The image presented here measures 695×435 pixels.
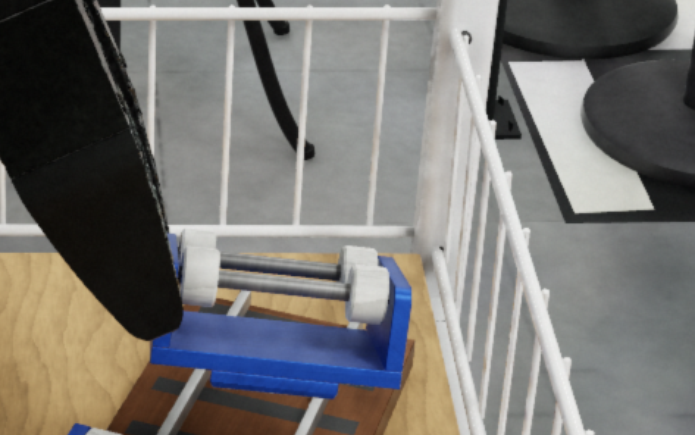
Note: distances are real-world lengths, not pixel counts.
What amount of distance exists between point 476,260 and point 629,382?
161.1 centimetres

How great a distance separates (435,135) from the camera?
0.59m

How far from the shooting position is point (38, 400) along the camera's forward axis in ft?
1.73

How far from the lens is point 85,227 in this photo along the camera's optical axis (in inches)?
15.82

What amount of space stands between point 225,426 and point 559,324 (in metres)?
1.72

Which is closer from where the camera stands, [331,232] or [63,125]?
[63,125]

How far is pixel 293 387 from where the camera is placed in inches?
17.11

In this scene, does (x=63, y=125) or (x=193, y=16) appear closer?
(x=63, y=125)

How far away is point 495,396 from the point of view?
2089 mm

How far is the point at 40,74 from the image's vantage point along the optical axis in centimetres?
39.1

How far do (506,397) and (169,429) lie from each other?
0.09 m

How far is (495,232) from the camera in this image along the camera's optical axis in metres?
2.36

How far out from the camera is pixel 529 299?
0.45m

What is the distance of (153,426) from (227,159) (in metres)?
0.12

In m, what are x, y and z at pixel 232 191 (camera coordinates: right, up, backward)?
(-0.141, 0.032, -2.404)

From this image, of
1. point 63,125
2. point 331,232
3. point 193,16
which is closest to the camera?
point 63,125

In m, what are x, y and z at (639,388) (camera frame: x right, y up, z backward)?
(0.311, -0.183, -2.117)

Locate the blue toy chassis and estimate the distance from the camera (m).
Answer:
[372,285], 0.435 m
